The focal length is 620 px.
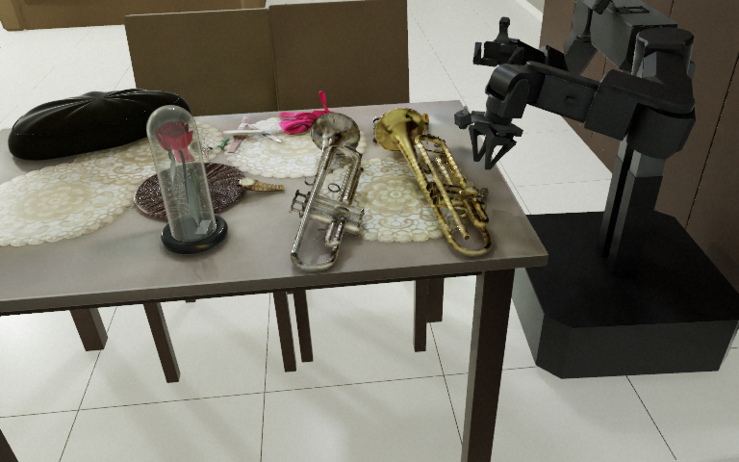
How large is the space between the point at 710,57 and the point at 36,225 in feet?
7.019

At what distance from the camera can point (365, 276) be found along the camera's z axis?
1.152 m

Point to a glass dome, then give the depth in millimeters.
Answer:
(209, 241), 1204 millimeters

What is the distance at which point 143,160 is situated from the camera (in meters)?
1.539

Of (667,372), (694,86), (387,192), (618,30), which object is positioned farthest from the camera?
(694,86)

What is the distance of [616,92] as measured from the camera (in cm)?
113.9

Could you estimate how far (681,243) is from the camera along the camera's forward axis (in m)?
2.086

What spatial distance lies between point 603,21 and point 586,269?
76.7 centimetres

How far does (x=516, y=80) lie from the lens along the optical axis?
3.934ft

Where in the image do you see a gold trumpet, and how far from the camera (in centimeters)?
(404, 137), 144.3 centimeters

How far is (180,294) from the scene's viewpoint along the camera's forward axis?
113.1cm

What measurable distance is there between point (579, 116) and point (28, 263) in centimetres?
110.6

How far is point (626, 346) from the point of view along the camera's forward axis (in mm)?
1812

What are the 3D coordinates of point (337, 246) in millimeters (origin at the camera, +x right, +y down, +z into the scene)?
(-62, 30, 1181)

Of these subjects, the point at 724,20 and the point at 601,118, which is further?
the point at 724,20

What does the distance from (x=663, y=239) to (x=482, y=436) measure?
3.451 ft

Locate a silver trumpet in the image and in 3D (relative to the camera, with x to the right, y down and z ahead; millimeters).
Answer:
[342, 135], at (-65, -226, 1459)

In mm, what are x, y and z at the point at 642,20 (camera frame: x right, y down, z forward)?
(661, -509, 1498)

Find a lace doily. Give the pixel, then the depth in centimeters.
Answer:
(69, 210), 134.9 centimeters

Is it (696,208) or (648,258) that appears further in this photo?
(696,208)

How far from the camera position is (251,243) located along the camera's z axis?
1.228 metres
